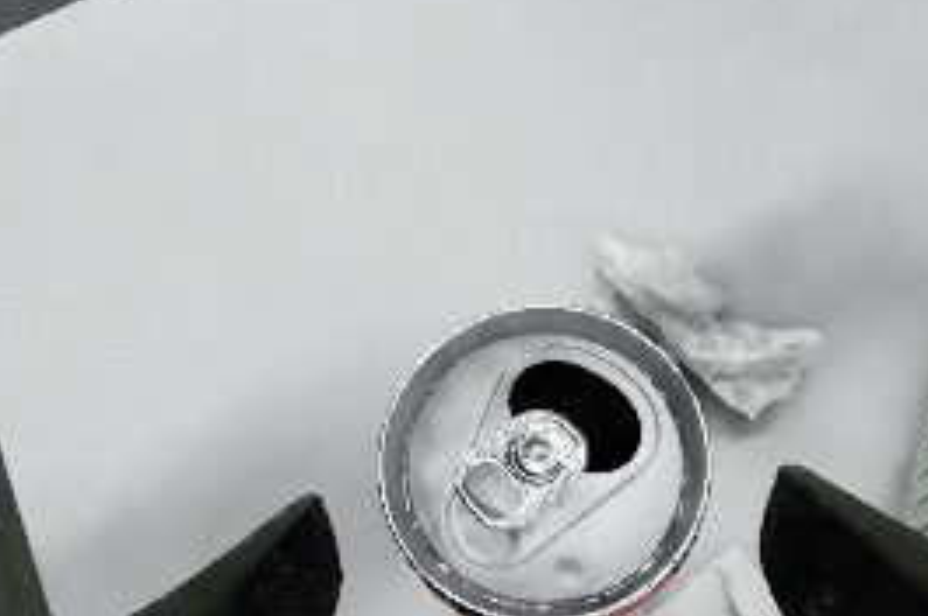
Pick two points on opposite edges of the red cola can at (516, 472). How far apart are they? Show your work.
Real size: about 5.3 cm
Endpoints: (378, 472), (710, 472)
Apparent size = 710 - 378 = 332 px
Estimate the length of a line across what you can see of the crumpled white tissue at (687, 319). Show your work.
Real size: about 9.8 cm
Endpoints: (599, 269), (794, 381)
Apparent size = sqrt((794 - 599)^2 + (381 - 269)^2) = 225 px
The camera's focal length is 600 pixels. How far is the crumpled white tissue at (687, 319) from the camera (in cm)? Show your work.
Distance = focal length * real size / apparent size = 600 * 9.8 / 225 = 26.1 cm
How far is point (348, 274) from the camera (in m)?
0.29
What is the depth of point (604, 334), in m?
0.11
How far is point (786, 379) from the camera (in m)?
0.23
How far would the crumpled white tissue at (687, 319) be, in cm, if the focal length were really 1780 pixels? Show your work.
Distance = focal length * real size / apparent size = 1780 * 9.8 / 225 = 77.5 cm
